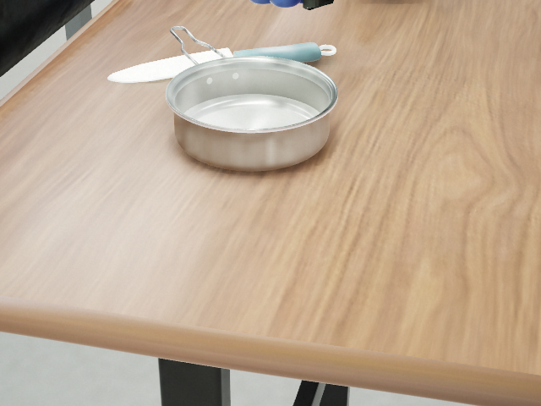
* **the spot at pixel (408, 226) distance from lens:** 48.9 centimetres
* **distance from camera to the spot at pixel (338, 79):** 63.7 centimetres
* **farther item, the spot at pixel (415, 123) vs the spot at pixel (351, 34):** the spot at pixel (351, 34)
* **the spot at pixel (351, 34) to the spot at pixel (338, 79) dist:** 7.7 centimetres
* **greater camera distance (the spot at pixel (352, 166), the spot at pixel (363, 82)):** the spot at pixel (363, 82)
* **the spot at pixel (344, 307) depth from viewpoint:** 43.4 centimetres
